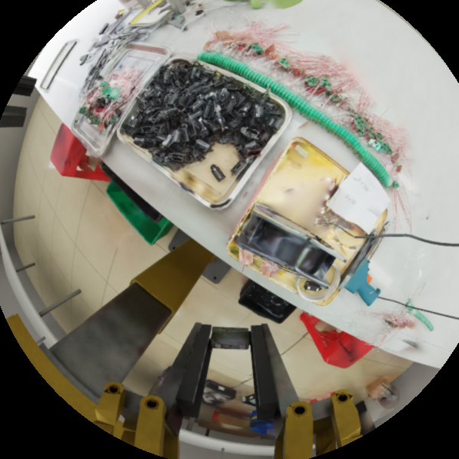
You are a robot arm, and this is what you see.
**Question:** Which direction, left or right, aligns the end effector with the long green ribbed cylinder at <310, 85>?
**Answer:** Right

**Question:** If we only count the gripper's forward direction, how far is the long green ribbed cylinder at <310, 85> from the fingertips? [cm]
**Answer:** 15.6 centimeters

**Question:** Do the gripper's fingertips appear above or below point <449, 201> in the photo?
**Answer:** Below

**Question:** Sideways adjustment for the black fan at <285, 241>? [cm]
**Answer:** Right 5.2 centimeters

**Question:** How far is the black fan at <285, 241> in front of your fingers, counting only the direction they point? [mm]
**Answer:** 60 millimeters

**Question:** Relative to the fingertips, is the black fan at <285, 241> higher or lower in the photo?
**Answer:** Higher

